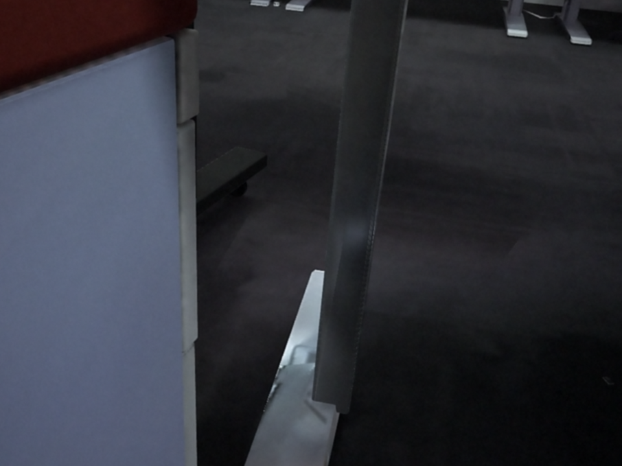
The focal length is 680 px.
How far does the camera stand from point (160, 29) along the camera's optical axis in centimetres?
30.9

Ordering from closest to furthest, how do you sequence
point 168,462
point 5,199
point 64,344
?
point 5,199 < point 64,344 < point 168,462

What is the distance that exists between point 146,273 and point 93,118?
100mm

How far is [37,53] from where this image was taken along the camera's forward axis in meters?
0.240

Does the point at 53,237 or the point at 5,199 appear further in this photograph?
the point at 53,237

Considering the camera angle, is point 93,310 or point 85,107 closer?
point 85,107

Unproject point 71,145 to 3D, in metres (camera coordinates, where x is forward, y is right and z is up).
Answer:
(0.275, -0.098, 0.036)

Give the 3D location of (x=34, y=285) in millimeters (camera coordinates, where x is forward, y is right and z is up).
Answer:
(275, -113, -22)

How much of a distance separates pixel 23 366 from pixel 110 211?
0.257 ft

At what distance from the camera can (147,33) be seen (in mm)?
300

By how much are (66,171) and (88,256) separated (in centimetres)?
4.5

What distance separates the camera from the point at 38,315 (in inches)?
11.09

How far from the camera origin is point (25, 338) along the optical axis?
0.277m

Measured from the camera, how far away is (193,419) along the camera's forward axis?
18.32 inches

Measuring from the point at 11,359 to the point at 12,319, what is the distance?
1.8cm

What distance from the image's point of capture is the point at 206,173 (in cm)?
122.4

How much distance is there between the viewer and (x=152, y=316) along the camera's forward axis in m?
0.372

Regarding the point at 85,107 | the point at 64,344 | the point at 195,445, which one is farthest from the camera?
the point at 195,445

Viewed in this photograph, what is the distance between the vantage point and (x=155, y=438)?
1.354 ft

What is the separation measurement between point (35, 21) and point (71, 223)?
87mm

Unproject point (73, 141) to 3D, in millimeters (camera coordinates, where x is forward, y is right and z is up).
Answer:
(276, -97, 37)

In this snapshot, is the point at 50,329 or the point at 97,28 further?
the point at 50,329

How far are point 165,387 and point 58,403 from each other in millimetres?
105
